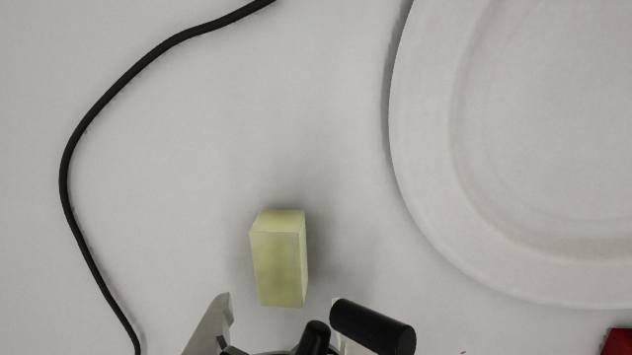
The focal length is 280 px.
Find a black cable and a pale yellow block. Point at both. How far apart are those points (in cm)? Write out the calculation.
Black cable: at (100, 104), depth: about 11.2 cm
Pale yellow block: at (287, 254), depth: about 11.2 cm
Offset in the image plane: about 9.8 cm
Depth offset = 11.2 - 11.2 = 0.0 cm
Total distance = sqrt(offset in the image plane^2 + depth offset^2) = sqrt(9.8^2 + 0.0^2) = 9.8 cm
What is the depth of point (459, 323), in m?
0.14
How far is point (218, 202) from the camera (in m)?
0.13
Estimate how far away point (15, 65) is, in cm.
11.3
